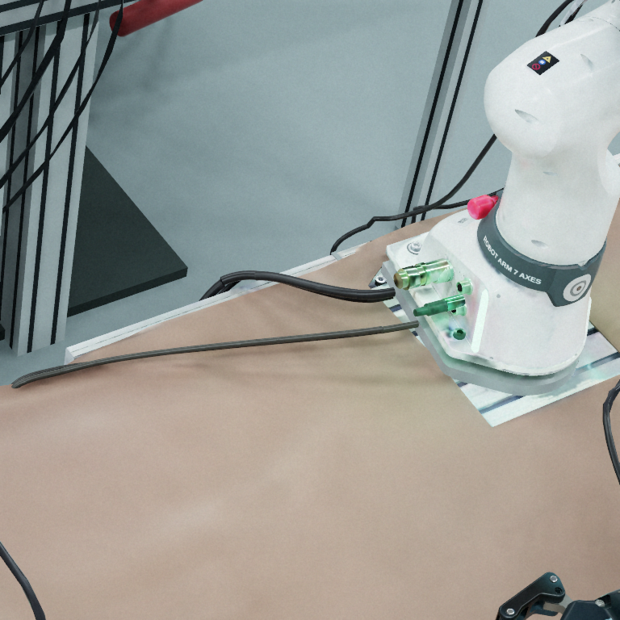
1. I need the actual distance from the point at 332,385 to the point at 467,403, not the on-screen one. (in m)
approximately 0.14 metres
2. What's the z-distance of the point at 222,243 from the camera, in m?
approximately 3.31 metres
3. Depth estimate for the point at 152,584, please. (in m)
approximately 1.86 metres
4. Out of the point at 356,300 and the point at 4,605, which one is the farther away?
the point at 356,300
5. Report the depth value at the point at 332,385. (in m)
approximately 2.08 metres
6. Find out if the point at 467,403 is farther than 3.4 metres from the camera
Reply YES or NO.
NO
